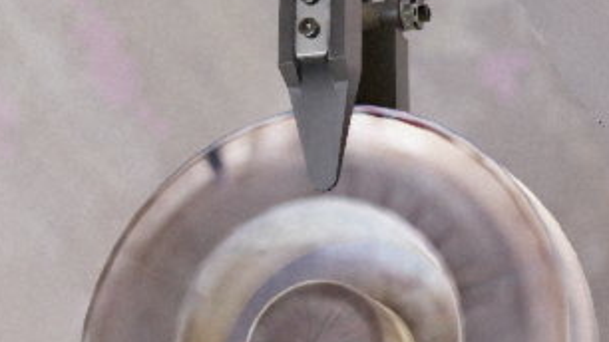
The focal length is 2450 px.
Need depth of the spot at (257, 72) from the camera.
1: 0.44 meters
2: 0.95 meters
2
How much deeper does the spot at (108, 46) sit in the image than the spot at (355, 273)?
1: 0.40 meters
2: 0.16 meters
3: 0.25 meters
3
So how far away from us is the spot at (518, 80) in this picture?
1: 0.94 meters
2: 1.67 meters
1
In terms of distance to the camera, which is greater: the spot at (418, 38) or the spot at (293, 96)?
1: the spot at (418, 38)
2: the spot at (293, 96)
1
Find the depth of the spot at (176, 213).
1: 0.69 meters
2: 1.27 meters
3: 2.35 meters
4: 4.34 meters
1
